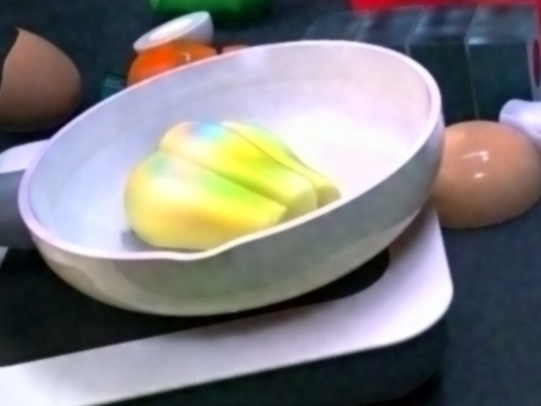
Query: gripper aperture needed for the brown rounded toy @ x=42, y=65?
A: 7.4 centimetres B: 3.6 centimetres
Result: B: 3.6 centimetres
